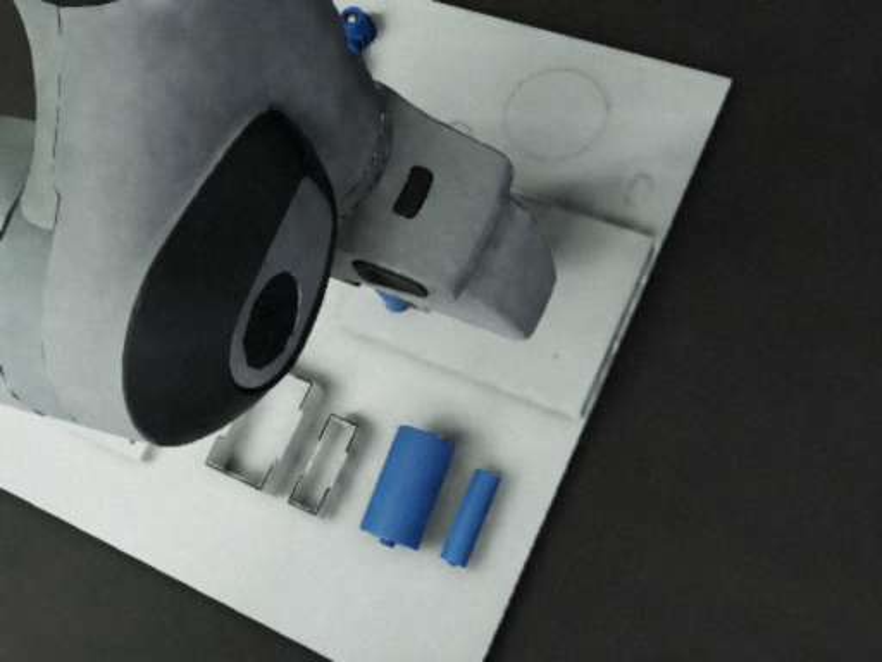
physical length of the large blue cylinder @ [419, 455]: 62 mm
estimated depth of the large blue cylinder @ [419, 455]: 538 mm
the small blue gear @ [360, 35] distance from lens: 660 mm
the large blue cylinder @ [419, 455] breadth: 32 mm
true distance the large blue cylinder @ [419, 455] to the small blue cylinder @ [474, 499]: 37 mm
